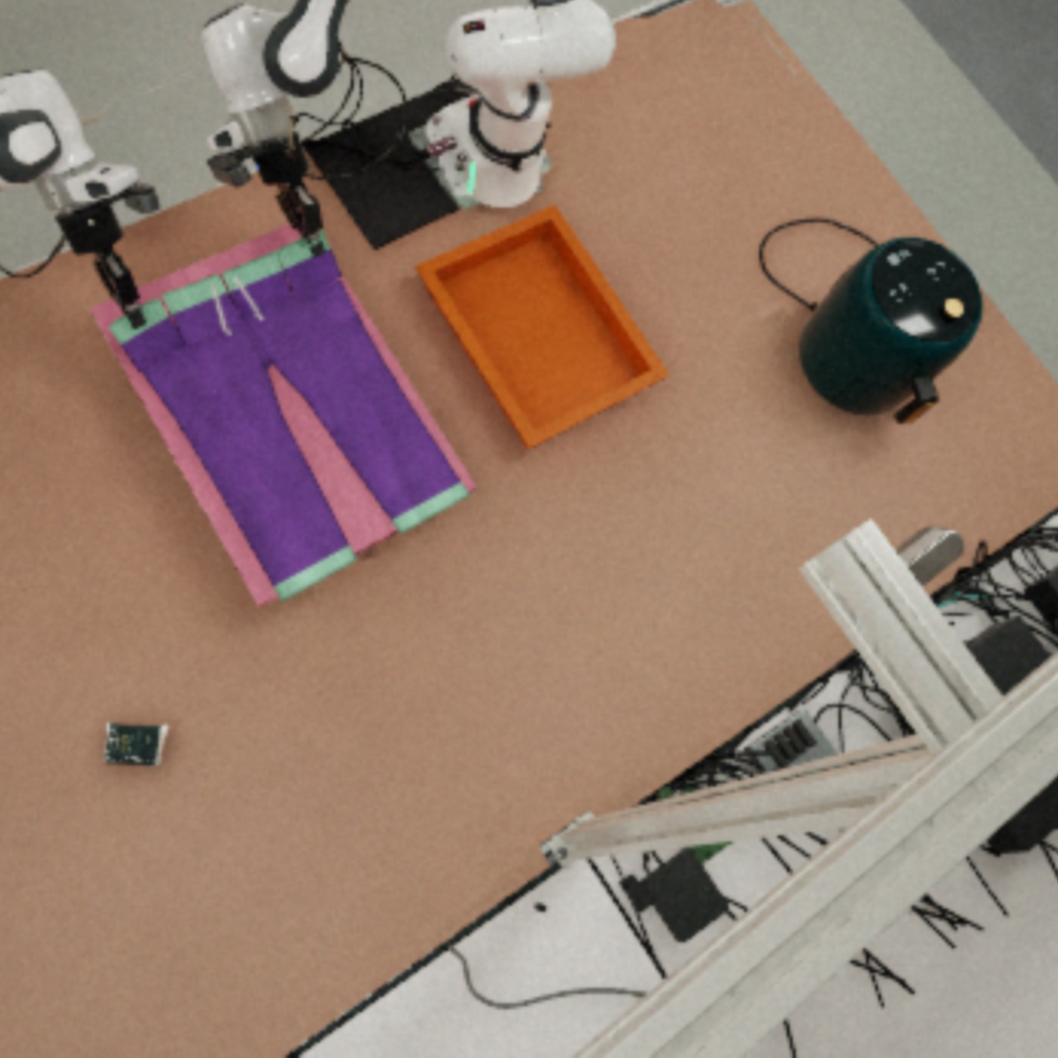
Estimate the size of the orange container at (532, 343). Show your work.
Actual size ≈ 36.2 cm
Edge pixels: (486, 235), (599, 414)
Size in the image = √((599 - 486)² + (414 - 235)²) = 212 px
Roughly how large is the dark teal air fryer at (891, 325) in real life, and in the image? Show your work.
Actual size ≈ 31.6 cm
Edge pixels: (843, 411), (938, 244)
Size in the image = √((938 - 843)² + (411 - 244)²) = 192 px
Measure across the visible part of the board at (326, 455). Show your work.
Actual size ≈ 31.4 cm
Edge pixels: (277, 369), (377, 545)
Size in the image = √((377 - 277)² + (545 - 369)²) = 202 px
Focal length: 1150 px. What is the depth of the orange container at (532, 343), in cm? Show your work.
Depth = focal length × actual size / size in the image = 1150 × 36.2 / 212 = 196.4 cm
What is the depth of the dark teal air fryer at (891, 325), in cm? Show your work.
Depth = focal length × actual size / size in the image = 1150 × 31.6 / 192 = 189.3 cm
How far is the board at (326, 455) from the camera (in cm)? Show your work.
Depth = focal length × actual size / size in the image = 1150 × 31.4 / 202 = 178.8 cm
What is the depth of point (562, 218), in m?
1.966
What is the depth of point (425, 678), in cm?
170.2
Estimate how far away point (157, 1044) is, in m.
1.473
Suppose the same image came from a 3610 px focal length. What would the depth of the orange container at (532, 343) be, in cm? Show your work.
Depth = focal length × actual size / size in the image = 3610 × 36.2 / 212 = 616.4 cm
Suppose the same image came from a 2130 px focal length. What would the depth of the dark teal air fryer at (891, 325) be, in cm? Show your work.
Depth = focal length × actual size / size in the image = 2130 × 31.6 / 192 = 350.6 cm
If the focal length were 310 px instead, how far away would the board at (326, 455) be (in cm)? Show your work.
Depth = focal length × actual size / size in the image = 310 × 31.4 / 202 = 48.2 cm
